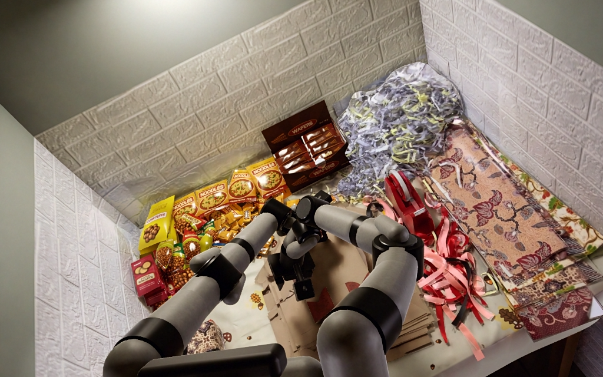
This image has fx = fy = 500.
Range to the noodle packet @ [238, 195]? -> Approx. 1.55m.
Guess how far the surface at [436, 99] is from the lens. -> Approx. 1.49m.
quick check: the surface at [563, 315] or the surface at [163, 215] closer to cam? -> The surface at [563, 315].
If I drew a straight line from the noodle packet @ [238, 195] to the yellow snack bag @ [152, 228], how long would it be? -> Approx. 0.27m.
